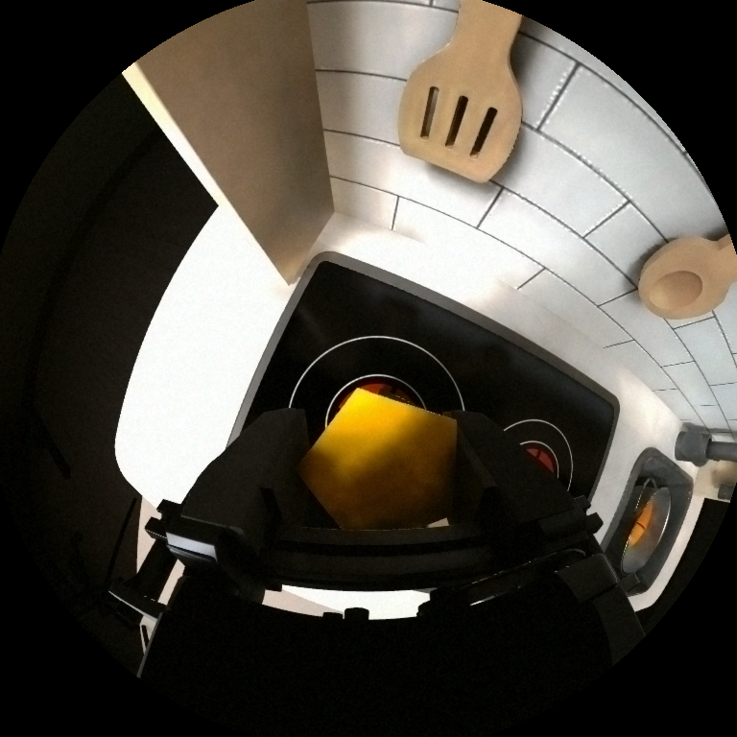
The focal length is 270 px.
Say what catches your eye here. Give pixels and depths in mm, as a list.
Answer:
- yellow block [363,454]: 58 mm
- wooden slotted spatula [419,142]: 73 mm
- wooden spoon [658,299]: 68 mm

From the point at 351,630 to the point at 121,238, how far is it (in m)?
1.581

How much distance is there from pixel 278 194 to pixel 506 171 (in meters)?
0.106

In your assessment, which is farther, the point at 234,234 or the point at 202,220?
the point at 202,220

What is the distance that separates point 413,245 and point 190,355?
17.6 cm

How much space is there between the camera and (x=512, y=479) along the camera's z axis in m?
0.043

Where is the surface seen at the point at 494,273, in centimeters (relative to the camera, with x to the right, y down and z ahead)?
(8.8, -6.6, 16.4)

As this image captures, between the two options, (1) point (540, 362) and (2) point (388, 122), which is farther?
(1) point (540, 362)

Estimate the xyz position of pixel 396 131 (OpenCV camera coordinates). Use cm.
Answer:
(1.3, -11.0, 8.8)

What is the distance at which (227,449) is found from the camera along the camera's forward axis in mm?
52

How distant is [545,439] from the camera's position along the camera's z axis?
0.151 meters

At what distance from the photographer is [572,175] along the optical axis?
0.216ft

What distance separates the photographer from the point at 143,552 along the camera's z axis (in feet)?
0.812

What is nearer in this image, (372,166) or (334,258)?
(372,166)

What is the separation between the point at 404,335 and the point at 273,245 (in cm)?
9.1

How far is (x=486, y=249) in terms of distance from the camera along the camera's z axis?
0.144m

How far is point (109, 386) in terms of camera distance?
0.705 meters

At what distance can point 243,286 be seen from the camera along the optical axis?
16.6 cm
